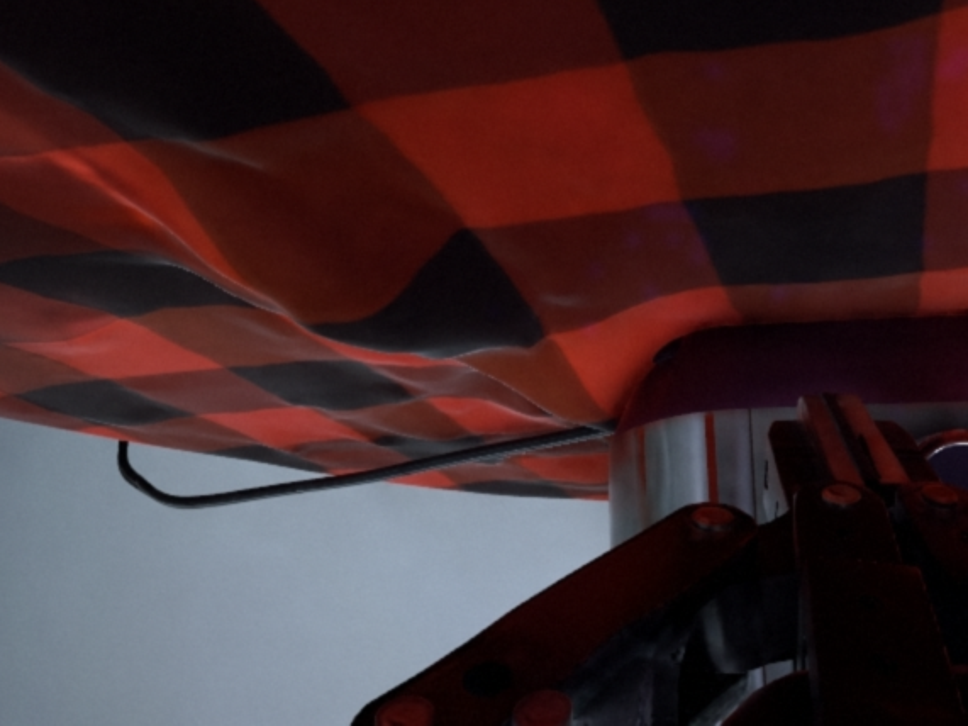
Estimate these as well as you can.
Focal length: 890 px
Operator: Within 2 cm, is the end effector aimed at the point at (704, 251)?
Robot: no
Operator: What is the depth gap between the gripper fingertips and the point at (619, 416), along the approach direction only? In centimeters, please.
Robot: 5.7 cm.
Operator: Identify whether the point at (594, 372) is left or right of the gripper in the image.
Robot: Left, as far as I can tell.
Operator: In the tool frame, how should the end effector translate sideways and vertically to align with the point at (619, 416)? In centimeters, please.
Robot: Shift 4.0 cm left and 2.1 cm down.
